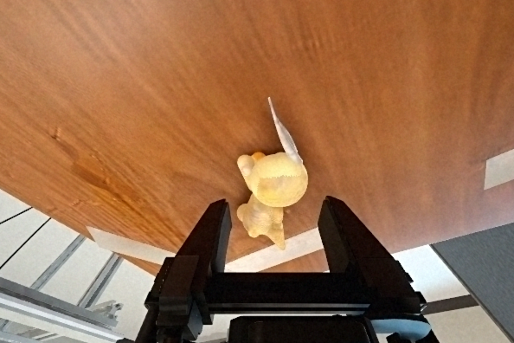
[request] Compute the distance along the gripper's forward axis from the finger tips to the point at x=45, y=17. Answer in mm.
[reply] 21 mm
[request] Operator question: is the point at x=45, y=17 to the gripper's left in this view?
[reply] Yep
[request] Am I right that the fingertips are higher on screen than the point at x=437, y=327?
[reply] Yep
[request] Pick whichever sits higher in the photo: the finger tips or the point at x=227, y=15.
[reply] The point at x=227, y=15
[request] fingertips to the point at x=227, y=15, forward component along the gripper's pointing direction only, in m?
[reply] 0.022 m
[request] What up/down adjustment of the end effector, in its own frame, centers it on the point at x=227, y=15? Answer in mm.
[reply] 94 mm up
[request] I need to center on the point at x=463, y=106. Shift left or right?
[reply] Right
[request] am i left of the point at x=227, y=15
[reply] Nope
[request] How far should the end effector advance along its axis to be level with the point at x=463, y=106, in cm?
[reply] 2.3 cm
